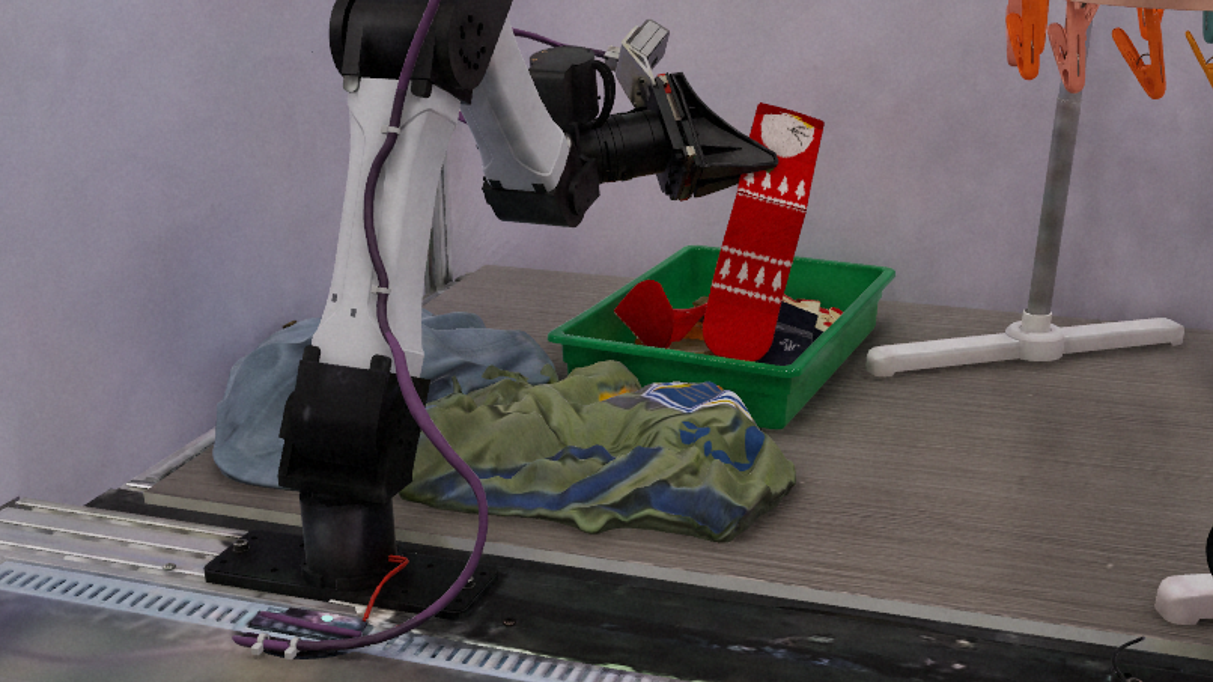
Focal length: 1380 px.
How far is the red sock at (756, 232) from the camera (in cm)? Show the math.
Physical size: about 6.7 cm
Edges: (726, 225), (797, 243)
Size in the image = sqrt((797 - 726)^2 + (243 - 225)^2) = 73 px
Distance = focal length * physical size / size in the image = 1380 * 6.7 / 73 = 126.7 cm
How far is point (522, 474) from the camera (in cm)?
108.3
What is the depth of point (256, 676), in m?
0.855
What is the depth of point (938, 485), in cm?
113.4
